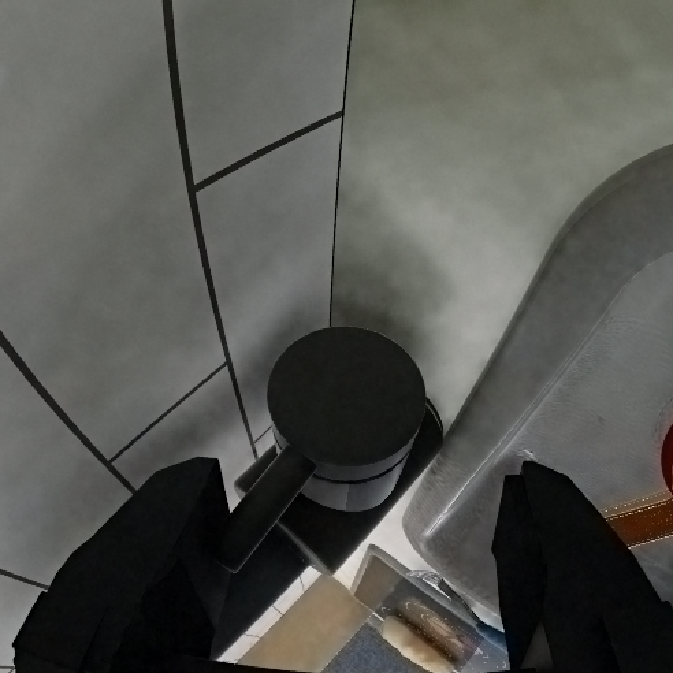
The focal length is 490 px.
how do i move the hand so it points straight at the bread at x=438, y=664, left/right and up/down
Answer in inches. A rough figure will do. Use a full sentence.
Along its own axes, the gripper should go toward the bread at x=438, y=664 by 2 inches right and 15 inches down.
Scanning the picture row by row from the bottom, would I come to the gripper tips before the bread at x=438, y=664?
No.
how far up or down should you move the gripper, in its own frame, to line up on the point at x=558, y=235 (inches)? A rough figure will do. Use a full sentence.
In the end effector frame, the vertical misalignment between the approach axis and the point at x=558, y=235 is 2 inches up.
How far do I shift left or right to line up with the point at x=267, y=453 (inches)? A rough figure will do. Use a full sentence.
The side-to-side move that centers the gripper on the point at x=267, y=453 is 1 inch left.
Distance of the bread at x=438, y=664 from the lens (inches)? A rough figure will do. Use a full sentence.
The bread at x=438, y=664 sits 15 inches from the camera.
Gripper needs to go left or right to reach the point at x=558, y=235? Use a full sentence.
From the hand's current position, the point at x=558, y=235 is to the right.
